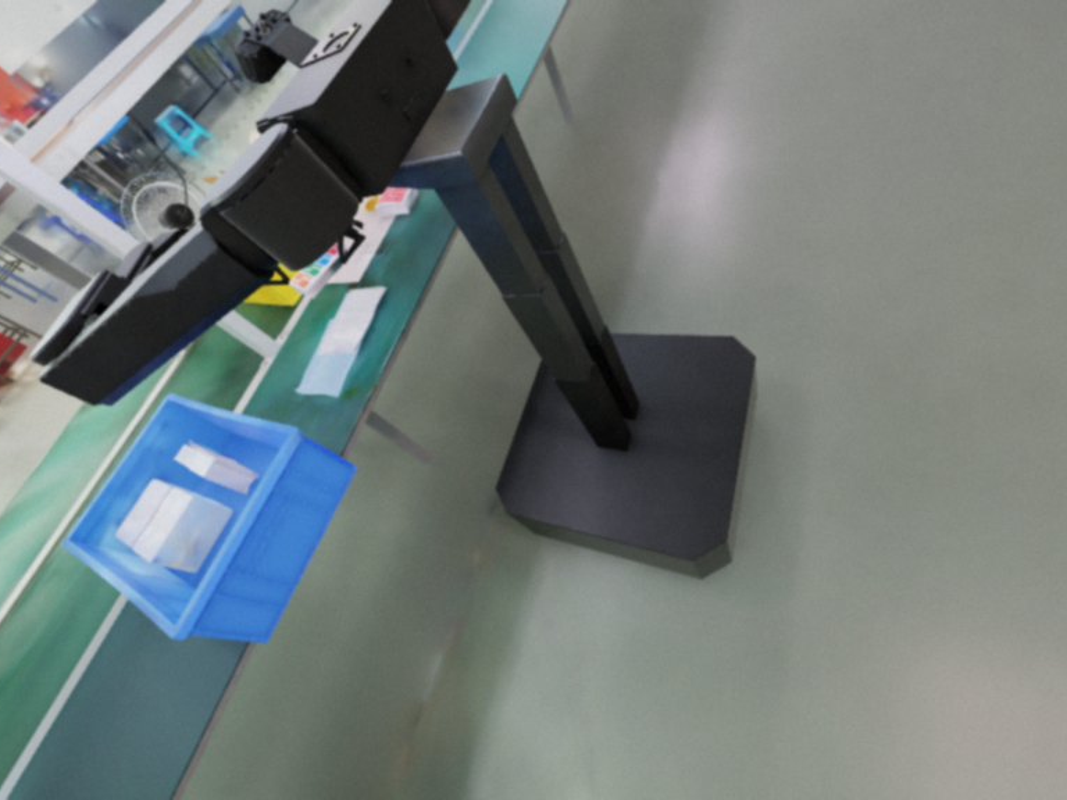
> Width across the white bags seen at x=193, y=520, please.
127 mm
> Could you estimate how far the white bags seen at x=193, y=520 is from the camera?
942 mm
